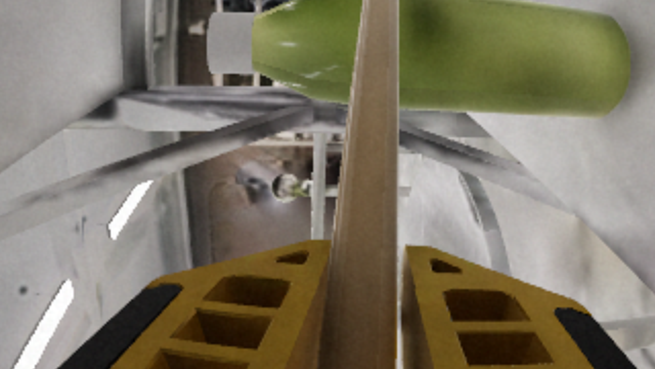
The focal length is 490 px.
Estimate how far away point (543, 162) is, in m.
0.350
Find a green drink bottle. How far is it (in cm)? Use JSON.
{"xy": [490, 62], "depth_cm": 22.7}
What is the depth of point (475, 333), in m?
0.061
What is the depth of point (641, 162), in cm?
23.2
